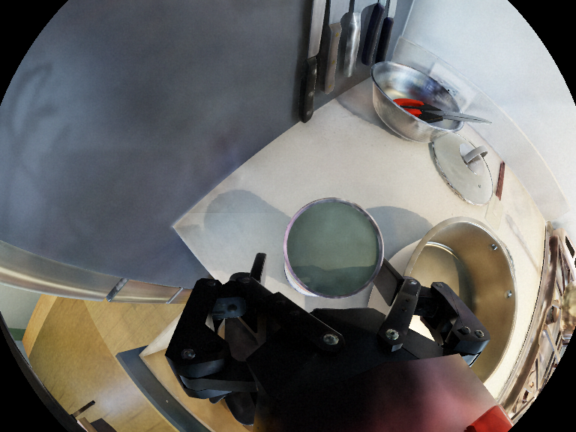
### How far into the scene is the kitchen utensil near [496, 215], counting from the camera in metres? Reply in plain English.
Somewhere near 0.276 m.

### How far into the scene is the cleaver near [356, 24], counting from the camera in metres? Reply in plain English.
Somewhere near 0.193 m.

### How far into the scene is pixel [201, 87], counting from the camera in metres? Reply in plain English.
Somewhere near 0.157 m.

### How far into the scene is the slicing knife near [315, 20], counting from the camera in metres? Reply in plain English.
Somewhere near 0.157 m.

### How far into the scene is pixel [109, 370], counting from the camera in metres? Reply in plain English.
Somewhere near 0.814 m.

